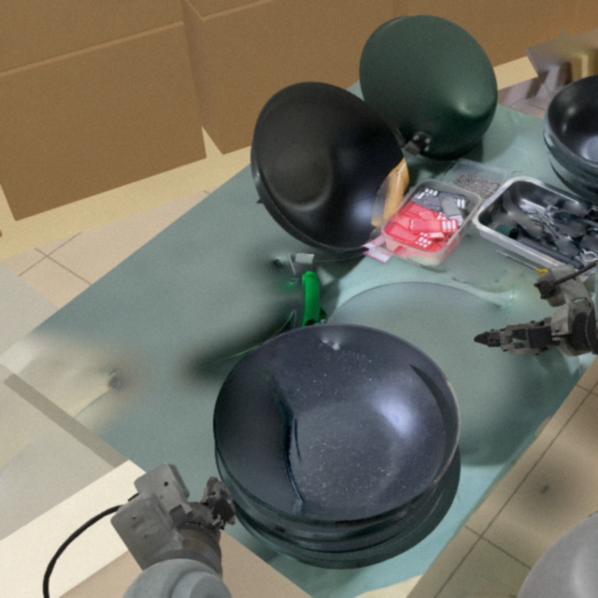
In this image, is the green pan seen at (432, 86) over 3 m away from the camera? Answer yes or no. no
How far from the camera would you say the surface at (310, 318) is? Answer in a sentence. Judging by eye, the surface at (310, 318) is 1.51 m from the camera.
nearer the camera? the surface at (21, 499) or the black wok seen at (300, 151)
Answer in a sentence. Comparing the surface at (21, 499) with the black wok seen at (300, 151), the nearer to the camera is the surface at (21, 499).
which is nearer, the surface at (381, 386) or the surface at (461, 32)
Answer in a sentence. Looking at the surface at (381, 386) and the surface at (461, 32), the camera sits closer to the surface at (381, 386).
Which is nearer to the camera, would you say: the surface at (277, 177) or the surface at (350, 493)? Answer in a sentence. Between the surface at (277, 177) and the surface at (350, 493), the one closer to the camera is the surface at (350, 493).
